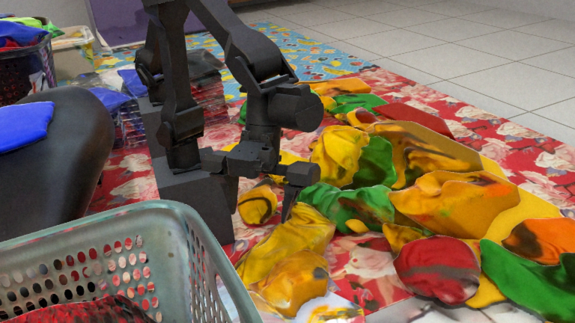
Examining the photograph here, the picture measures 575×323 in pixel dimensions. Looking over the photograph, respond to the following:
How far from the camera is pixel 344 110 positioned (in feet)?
5.326

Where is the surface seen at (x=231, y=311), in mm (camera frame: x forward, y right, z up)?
(898, -106, -286)

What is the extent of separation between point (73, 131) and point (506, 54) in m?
1.911

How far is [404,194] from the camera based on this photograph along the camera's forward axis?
1010mm

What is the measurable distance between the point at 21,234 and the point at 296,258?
484 mm

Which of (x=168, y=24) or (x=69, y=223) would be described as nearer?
(x=69, y=223)

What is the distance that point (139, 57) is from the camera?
1.310 metres

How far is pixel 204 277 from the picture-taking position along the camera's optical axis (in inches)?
25.12

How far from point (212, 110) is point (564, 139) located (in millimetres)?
1134

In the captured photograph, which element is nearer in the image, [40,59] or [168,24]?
[168,24]

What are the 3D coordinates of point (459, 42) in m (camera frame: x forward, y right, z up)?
(2.386, 0.868, 0.600)

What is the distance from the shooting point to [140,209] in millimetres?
686

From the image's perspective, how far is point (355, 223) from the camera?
1.059 metres

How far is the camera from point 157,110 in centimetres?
133.8

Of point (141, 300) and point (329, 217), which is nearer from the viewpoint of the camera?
point (141, 300)

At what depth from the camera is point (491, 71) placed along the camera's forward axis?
1989 millimetres

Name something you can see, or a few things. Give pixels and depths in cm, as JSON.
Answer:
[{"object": "small yellow cloth", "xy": [257, 201], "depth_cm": 117.0}, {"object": "grey plastic basket", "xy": [174, 294], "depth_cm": 73.9}]

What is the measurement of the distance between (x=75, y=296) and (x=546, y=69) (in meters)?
1.964
